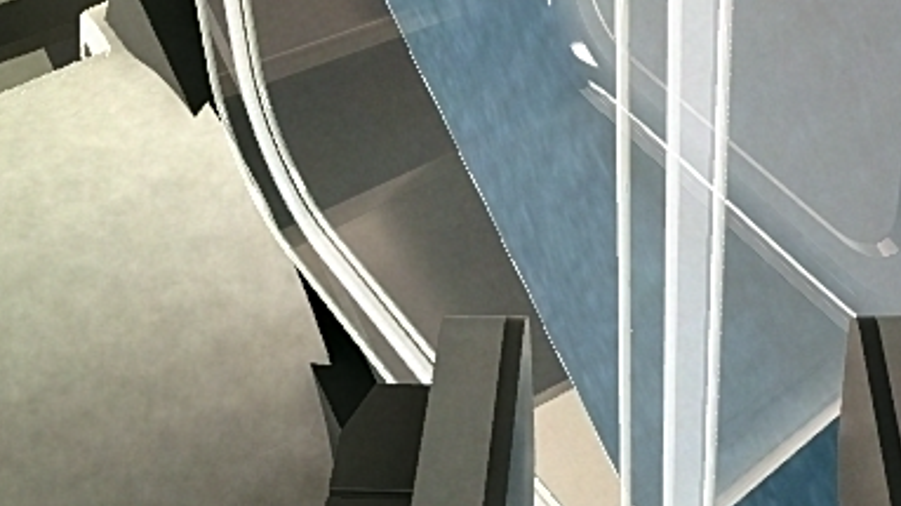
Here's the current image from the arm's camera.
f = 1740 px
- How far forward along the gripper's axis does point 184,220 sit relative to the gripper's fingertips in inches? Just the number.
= 9.5
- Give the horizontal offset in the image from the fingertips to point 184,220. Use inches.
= left by 4.7
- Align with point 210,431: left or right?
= left
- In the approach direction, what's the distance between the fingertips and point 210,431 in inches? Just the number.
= 8.2
